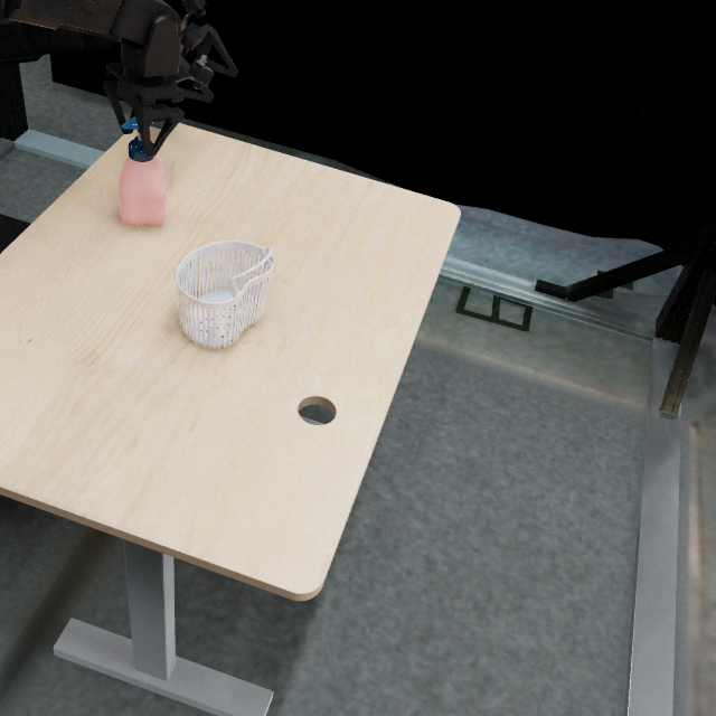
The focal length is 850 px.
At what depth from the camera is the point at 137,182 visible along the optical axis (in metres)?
1.25

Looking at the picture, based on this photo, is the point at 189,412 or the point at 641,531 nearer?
the point at 189,412

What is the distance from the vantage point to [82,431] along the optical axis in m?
1.02

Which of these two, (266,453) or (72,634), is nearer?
(266,453)

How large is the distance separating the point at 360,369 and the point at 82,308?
39.1 cm

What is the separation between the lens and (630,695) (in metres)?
1.52

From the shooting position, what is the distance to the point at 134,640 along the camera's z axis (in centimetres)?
133.4

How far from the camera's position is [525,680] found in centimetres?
152.7

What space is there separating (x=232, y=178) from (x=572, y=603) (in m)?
1.03

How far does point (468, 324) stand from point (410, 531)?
0.67 metres

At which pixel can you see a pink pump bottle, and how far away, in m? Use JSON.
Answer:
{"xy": [150, 203], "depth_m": 1.270}

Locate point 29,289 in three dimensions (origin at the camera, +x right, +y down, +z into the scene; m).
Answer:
(-0.455, -0.095, 1.177)

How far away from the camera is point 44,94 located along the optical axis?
105.33 inches

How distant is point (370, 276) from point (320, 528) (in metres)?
0.47

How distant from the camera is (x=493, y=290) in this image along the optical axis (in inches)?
89.49

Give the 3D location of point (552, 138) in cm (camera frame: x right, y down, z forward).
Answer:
(49.8, -56.4, 217.8)

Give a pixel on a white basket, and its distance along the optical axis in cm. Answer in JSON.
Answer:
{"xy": [218, 303], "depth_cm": 107.5}

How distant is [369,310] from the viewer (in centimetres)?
124.8
